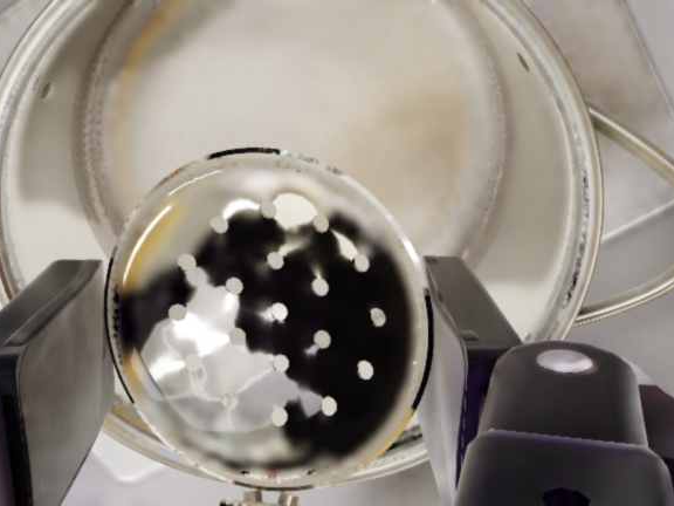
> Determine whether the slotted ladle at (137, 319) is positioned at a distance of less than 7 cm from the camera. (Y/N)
N
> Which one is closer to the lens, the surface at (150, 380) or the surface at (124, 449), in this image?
The surface at (150, 380)
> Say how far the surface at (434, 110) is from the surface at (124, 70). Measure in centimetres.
8.2 cm
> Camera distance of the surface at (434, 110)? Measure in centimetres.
22.6 cm
